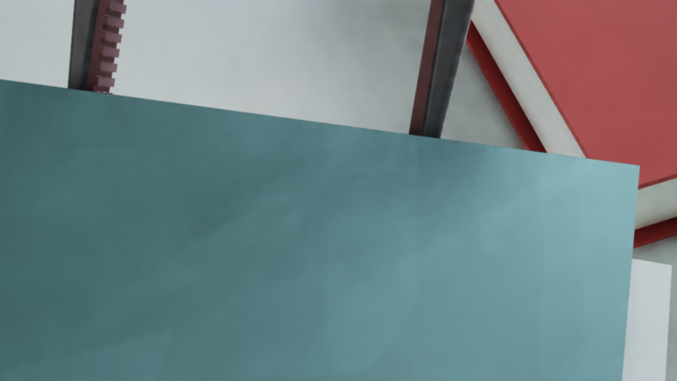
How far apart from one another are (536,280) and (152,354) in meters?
0.090

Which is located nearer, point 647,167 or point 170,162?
point 170,162

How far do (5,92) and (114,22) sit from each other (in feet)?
0.119

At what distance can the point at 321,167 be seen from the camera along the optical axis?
39.3 cm

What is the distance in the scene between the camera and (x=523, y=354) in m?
0.359

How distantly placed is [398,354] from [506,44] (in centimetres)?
23.9

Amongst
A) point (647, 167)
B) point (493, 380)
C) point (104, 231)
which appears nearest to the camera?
point (493, 380)

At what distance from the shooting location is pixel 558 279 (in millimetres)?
372

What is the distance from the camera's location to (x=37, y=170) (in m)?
0.393

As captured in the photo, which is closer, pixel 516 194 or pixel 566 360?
pixel 566 360

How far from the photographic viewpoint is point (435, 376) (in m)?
0.356

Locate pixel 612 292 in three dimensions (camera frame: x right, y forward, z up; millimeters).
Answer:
(64, 370, -24)

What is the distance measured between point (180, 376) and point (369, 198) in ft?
0.216

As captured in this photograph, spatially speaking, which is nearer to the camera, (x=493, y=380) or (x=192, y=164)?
(x=493, y=380)

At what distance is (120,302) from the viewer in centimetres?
36.9

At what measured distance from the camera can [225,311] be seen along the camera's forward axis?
36.7 centimetres

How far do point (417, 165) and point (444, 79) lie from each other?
0.030 metres

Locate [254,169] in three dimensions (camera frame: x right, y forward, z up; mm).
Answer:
(-21, 393, 5)

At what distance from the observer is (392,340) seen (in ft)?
1.187

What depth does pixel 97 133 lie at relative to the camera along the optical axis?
0.400m

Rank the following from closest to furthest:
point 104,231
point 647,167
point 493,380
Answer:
point 493,380
point 104,231
point 647,167

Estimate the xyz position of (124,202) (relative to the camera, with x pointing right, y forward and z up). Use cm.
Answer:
(-5.2, 38.7, -0.3)
